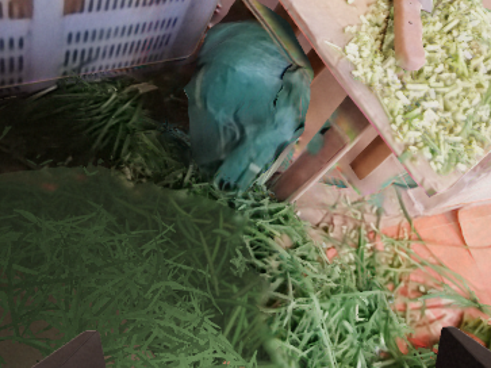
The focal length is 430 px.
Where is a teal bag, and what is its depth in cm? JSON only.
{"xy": [259, 54], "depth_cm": 55.7}
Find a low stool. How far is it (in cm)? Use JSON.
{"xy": [307, 164], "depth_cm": 64.5}
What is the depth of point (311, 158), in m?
0.635
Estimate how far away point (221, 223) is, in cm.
66.7
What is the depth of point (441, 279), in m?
0.841
